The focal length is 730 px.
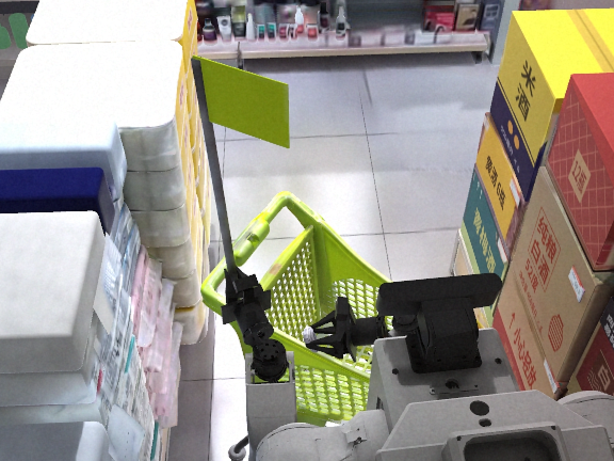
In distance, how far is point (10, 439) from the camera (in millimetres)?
1175

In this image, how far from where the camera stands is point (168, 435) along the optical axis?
210.6 centimetres

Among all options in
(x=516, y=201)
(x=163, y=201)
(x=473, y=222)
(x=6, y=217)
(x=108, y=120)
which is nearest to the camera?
(x=6, y=217)

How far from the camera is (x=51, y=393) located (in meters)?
1.225

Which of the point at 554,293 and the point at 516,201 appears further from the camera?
the point at 516,201

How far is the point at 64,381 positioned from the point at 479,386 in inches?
26.35

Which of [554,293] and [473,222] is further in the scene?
[473,222]

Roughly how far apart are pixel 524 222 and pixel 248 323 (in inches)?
31.05

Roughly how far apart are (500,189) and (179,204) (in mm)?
867

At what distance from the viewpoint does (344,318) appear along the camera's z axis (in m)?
1.445

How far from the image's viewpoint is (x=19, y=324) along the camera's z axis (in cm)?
113.7

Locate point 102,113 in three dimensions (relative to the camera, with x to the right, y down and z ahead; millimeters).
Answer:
(-452, -258, 1610)

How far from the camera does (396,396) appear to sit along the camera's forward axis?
3.232ft

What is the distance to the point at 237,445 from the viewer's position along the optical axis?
1.973 m

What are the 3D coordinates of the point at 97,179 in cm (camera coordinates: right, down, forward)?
(-39.4, -9.5, 137.0)

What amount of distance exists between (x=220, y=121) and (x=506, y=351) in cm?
118.4

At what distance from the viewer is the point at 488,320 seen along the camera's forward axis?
2.170m

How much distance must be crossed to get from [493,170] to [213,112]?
1097mm

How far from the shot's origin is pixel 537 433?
82.4 cm

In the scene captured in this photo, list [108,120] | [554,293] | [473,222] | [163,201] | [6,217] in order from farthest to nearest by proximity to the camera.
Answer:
[473,222], [163,201], [554,293], [108,120], [6,217]

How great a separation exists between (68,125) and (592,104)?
40.76 inches

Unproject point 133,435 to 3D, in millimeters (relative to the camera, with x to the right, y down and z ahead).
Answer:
(-303, 359, 1273)
